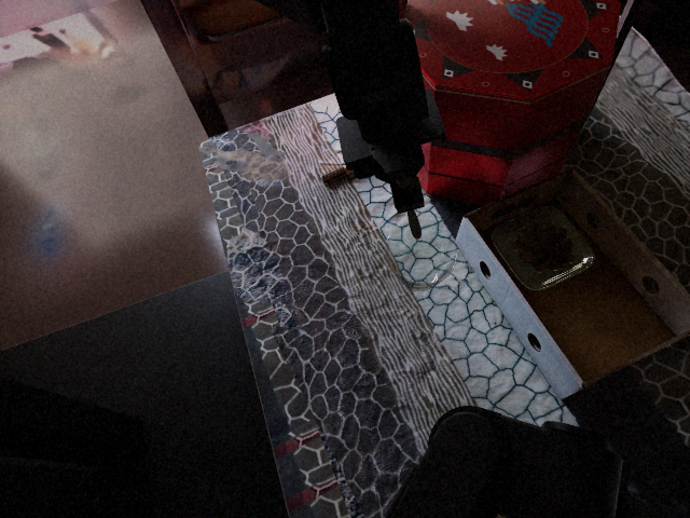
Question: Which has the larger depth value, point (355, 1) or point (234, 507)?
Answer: Point (234, 507)

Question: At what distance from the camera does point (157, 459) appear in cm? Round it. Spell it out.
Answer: Seventy-five centimetres

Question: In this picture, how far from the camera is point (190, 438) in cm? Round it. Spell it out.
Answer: Seventy-six centimetres

